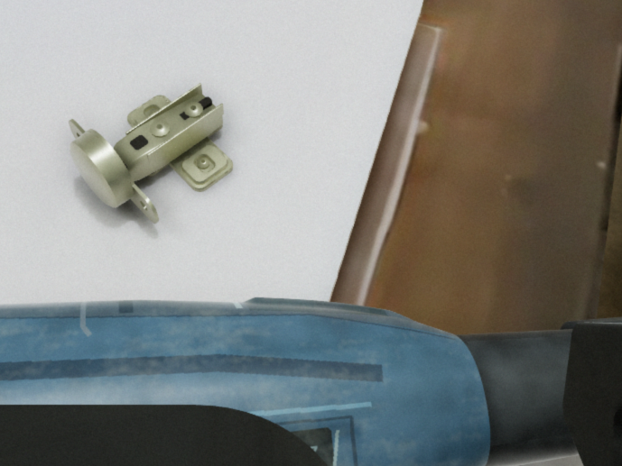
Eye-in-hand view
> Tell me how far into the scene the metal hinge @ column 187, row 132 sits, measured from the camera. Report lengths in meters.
about 0.320 m
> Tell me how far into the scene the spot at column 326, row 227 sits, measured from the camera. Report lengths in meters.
about 0.321 m
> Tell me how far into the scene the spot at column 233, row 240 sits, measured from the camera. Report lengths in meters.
about 0.315 m
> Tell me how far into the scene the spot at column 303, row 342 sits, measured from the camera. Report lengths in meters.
about 0.215 m
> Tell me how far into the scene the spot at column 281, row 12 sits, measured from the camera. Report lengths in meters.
about 0.378 m
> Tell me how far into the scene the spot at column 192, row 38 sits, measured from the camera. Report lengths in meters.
about 0.367 m
